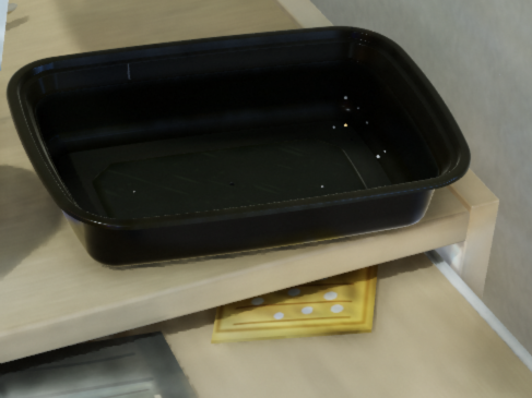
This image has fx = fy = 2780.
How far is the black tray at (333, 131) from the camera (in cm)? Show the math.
True size: about 22.6 cm
Edges: (33, 168), (453, 115)
Apparent size = sqrt((453 - 33)^2 + (168 - 115)^2) = 423 px
Depth = focal length * true size / apparent size = 2780 * 22.6 / 423 = 148.5 cm
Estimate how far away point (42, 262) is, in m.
1.383
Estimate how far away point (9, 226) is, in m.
1.404
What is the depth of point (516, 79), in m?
1.607
